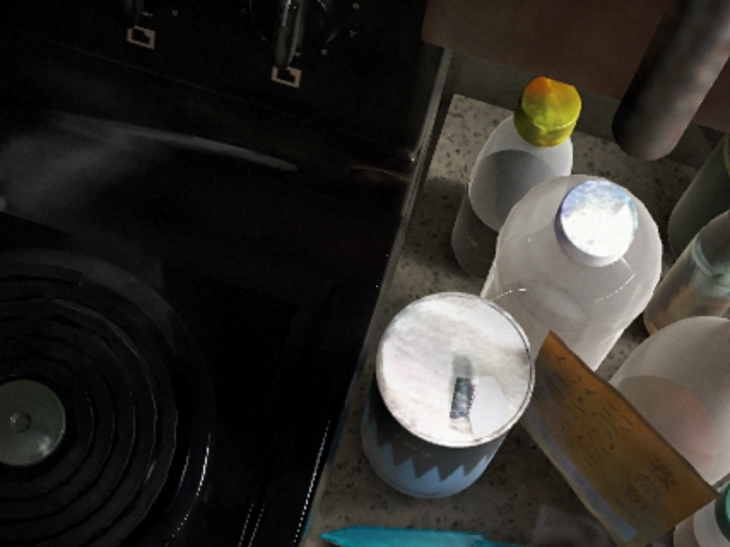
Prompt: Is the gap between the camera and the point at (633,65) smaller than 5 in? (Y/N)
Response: N

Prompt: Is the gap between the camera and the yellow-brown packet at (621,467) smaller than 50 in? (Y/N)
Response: Y

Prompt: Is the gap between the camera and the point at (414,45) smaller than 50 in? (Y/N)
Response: Y

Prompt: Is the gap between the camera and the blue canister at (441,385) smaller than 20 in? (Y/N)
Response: N

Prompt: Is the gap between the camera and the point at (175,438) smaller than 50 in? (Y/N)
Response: Y

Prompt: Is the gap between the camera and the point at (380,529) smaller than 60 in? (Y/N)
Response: Y

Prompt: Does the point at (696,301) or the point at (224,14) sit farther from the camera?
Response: the point at (696,301)

